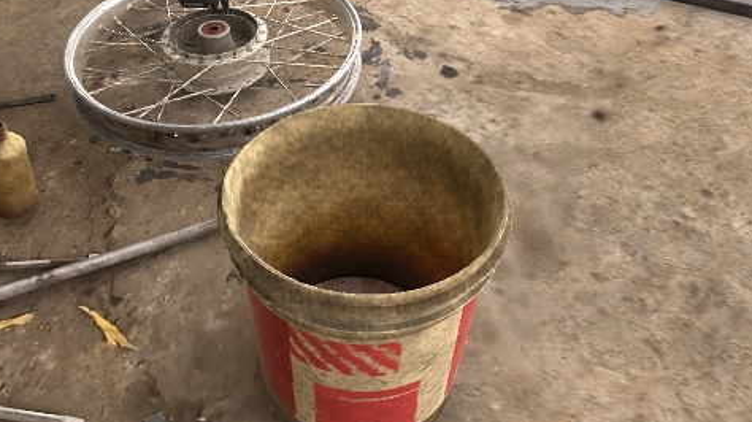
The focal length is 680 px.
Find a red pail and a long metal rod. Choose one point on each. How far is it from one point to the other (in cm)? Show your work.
Red pail: at (406, 253), depth: about 67.2 cm
Long metal rod: at (194, 232), depth: about 76.8 cm
Gap in the image plane: about 22.6 cm
Depth gap = 76.8 - 67.2 = 9.6 cm
Distance = sqrt(gap in the image plane^2 + depth gap^2) = sqrt(22.6^2 + 9.6^2) = 24.6 cm
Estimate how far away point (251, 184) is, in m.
0.57
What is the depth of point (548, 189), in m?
0.83
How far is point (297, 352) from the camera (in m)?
0.51
